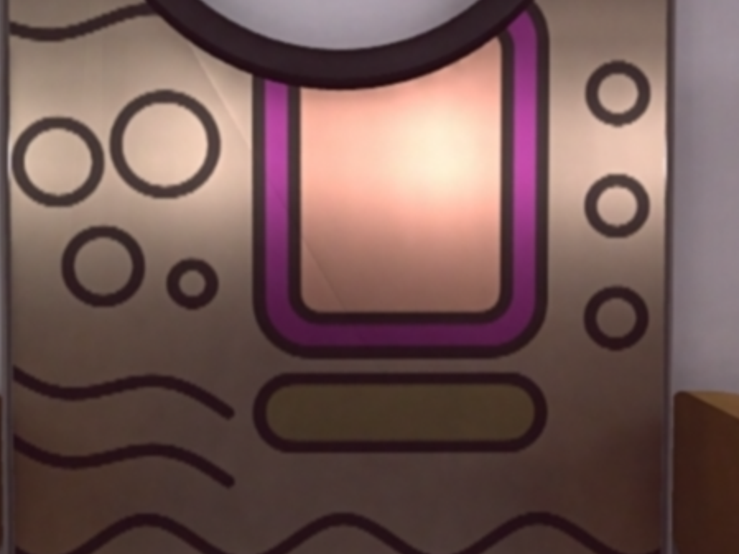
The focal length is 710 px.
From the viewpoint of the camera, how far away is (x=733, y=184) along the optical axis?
9.7 cm

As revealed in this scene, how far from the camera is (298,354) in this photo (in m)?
0.080

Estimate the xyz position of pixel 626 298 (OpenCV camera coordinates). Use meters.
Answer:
(0.029, 0.002, 0.082)

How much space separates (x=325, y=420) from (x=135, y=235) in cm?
3.0

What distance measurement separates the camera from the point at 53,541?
7.9 cm

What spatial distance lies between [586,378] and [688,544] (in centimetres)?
2.3

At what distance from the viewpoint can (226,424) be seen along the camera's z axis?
8.0 cm

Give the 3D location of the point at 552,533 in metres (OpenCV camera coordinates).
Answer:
(0.021, 0.029, 0.082)

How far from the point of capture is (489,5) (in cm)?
7.8

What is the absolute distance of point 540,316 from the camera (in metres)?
0.082

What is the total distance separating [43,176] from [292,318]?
32 millimetres

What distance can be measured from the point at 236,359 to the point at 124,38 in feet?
0.125

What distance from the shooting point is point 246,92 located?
3.10 inches

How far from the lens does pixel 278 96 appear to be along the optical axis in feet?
0.259

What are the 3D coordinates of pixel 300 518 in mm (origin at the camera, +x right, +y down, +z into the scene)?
(-8, 27, 81)

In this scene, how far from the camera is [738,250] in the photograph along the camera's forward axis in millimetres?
97

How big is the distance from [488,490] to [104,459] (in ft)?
0.143

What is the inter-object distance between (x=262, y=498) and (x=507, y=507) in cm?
2.8
